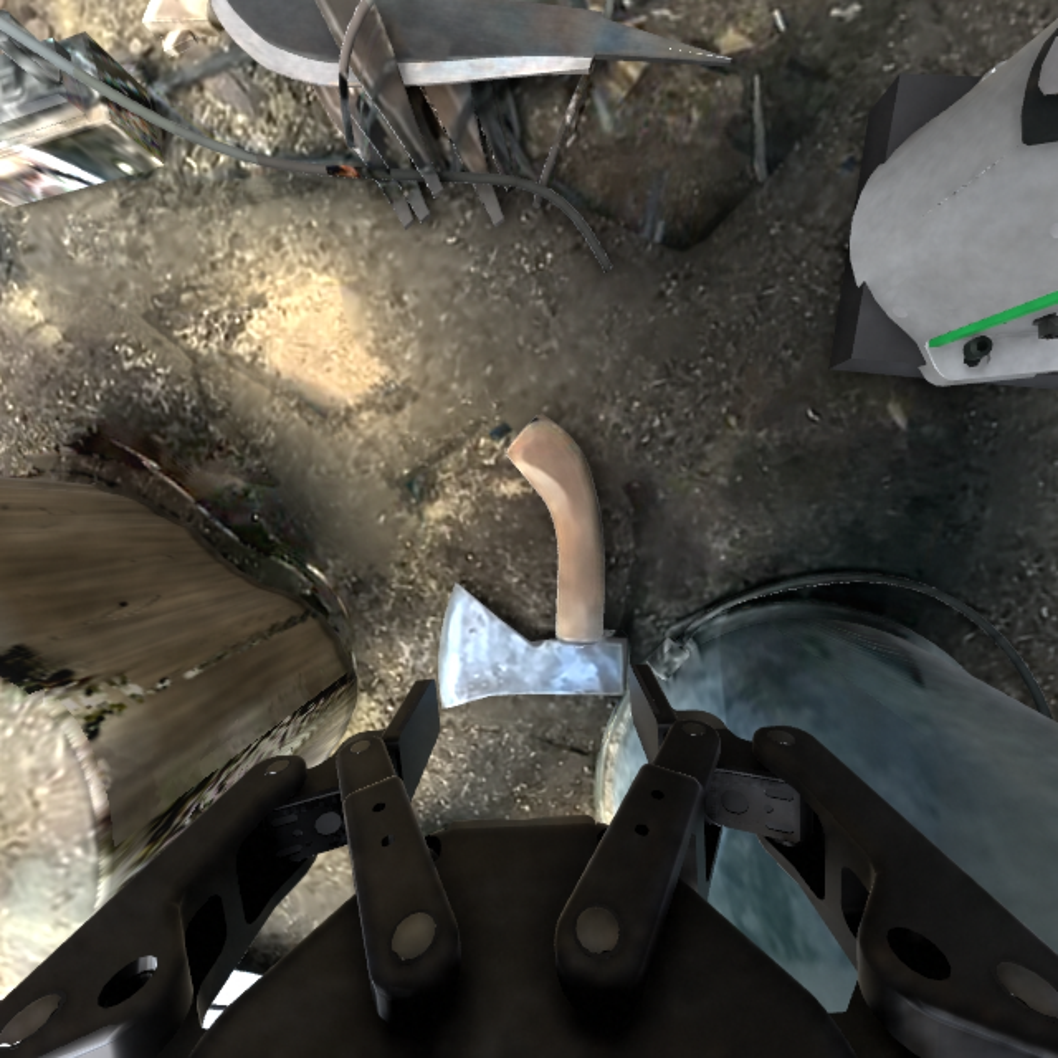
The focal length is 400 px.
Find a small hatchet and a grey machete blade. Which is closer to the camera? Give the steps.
Small hatchet: pixel (503, 665), depth ≈ 29.3 cm
Grey machete blade: pixel (480, 50), depth ≈ 26.5 cm
Compare the depths: 26.5 < 29.3
Answer: grey machete blade
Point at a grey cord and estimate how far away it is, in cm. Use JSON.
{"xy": [278, 164], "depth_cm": 27.0}
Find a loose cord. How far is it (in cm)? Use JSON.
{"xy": [347, 123], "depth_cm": 25.8}
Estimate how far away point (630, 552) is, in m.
0.295
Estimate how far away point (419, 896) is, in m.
0.061
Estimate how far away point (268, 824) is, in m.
0.094
